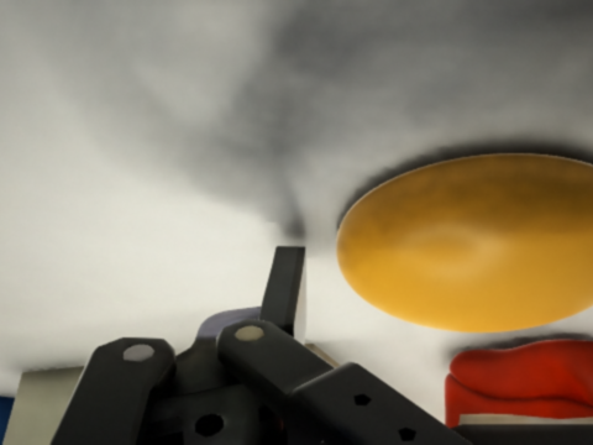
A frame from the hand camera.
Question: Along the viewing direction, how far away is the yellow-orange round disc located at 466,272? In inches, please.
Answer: about 5.2 inches

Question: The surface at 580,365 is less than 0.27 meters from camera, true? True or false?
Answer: true

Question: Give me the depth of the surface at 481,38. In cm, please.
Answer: about 9.9 centimeters

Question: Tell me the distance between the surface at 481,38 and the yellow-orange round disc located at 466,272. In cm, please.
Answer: about 5.1 centimeters

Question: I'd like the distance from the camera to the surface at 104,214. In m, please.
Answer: about 0.155 meters

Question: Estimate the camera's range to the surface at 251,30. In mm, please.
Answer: about 101 millimeters

